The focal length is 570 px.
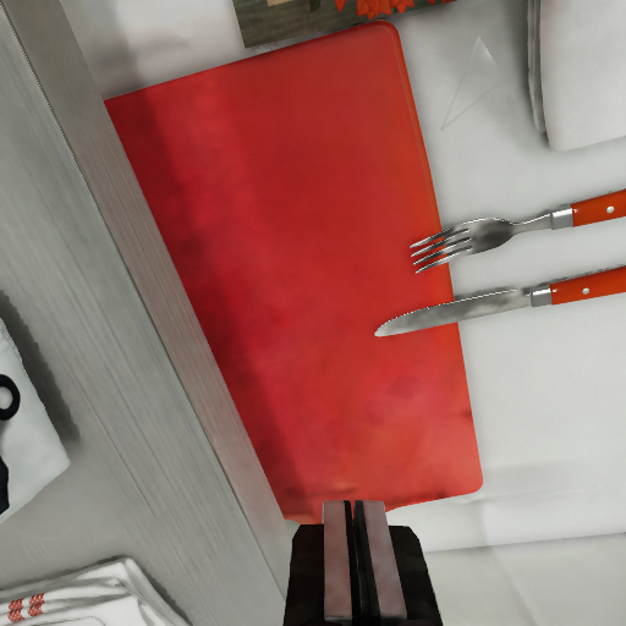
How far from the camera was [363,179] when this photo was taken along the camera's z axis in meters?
0.365

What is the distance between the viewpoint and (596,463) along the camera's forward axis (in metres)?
0.471

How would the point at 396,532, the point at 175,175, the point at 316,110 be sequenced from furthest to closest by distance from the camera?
the point at 175,175 > the point at 316,110 > the point at 396,532

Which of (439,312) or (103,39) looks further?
(439,312)

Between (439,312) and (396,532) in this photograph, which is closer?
(396,532)

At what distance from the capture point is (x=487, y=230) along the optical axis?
1.241 ft

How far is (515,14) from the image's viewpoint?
32.1 centimetres

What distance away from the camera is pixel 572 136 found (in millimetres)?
329

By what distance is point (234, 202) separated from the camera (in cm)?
38.2

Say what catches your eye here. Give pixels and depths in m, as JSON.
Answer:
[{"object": "red handled fork", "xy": [608, 204], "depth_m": 0.356}]

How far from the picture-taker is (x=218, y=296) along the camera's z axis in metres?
0.419

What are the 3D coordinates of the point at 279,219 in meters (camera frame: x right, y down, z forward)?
(-0.023, -0.063, 0.385)

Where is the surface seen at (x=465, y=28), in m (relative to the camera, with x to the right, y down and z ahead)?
(0.088, -0.164, 0.327)

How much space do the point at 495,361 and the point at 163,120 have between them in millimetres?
293

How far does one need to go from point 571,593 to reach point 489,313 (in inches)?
10.20

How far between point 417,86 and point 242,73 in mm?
106

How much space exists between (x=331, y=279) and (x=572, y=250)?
16.5cm

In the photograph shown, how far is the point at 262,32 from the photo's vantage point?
0.334m
